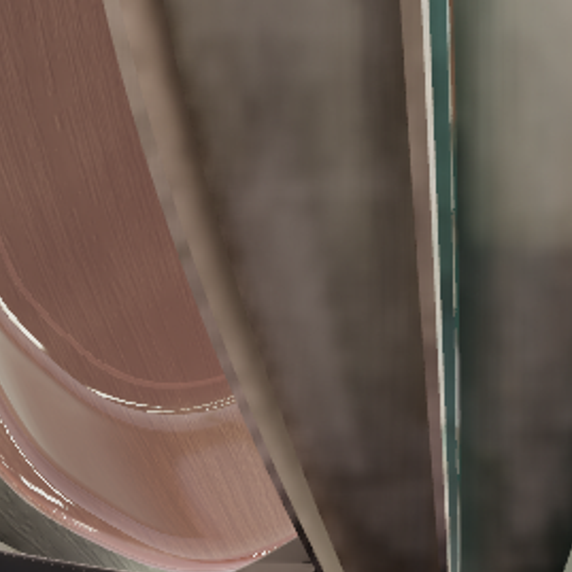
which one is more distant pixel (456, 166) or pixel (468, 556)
Pixel (468, 556).
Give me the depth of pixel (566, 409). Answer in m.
0.051 metres.
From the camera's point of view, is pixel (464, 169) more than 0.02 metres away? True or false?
True.
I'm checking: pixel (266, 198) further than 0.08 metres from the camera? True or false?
False.
